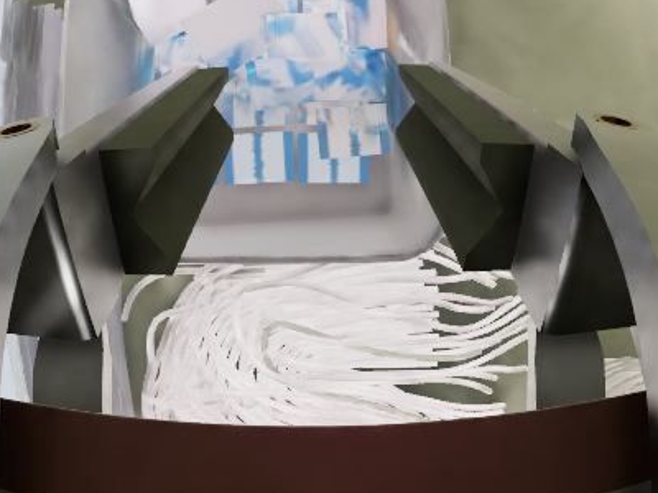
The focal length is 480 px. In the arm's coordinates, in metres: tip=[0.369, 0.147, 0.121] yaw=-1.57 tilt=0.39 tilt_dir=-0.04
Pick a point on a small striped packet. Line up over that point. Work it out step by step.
Small striped packet: pixel (336, 129)
Spot straight below the gripper: (310, 132)
Offset right in the picture ≈ 0.011 m
Offset up in the picture ≈ 0.001 m
Picture right, in the arm's axes = (cos(yaw), sin(yaw)) = (cos(-1.57), sin(-1.57)) = (0.001, -1.000)
Picture up, in the arm's axes = (-sin(yaw), cos(yaw)) = (1.000, 0.001)
Move = offset right × picture right + offset up × picture up = 0.011 × (0.001, -1.000) + 0.001 × (1.000, 0.001) = (0.001, -0.011) m
Target = tip + move = (0.369, 0.147) + (0.001, -0.011) = (0.370, 0.136) m
Distance to move = √(0.001² + (-0.011)²) = 0.011 m
Lined up already (within 0.02 m)? 0.011 < 0.02, so yes
